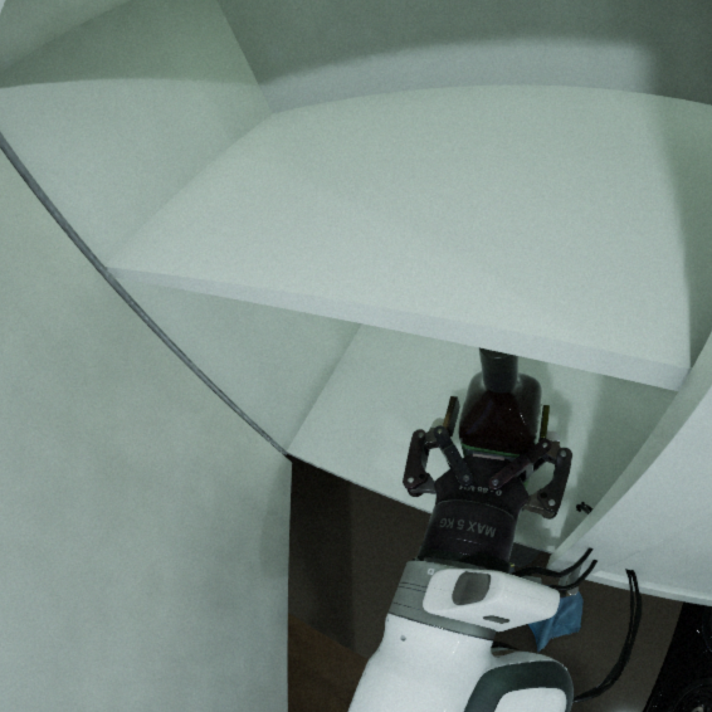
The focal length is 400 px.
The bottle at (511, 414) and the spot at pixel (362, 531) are 80.5 cm apart.
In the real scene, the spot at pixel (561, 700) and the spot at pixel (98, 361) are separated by 47.9 cm, point to point.
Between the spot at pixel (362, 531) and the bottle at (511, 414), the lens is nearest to the bottle at (511, 414).
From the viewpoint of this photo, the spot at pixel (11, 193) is 22.7 cm away.
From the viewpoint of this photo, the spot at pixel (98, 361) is 31.3 cm away.
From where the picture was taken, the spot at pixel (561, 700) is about 19.6 cm away.
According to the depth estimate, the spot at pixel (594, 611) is 68.0 cm from the camera.
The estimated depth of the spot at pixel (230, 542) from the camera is 44.1 cm.
